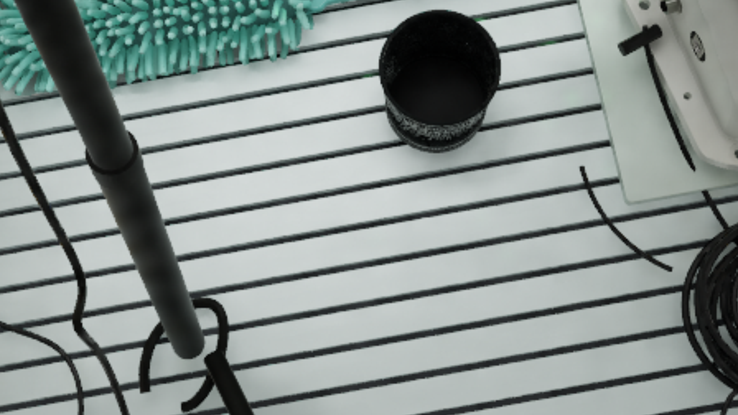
how wide the bin is? Answer in a sentence.

It measures about 8.4 centimeters.

Give me the depth of the bin. Tell me briefly.

Roughly 98.3 centimeters from the viewpoint.

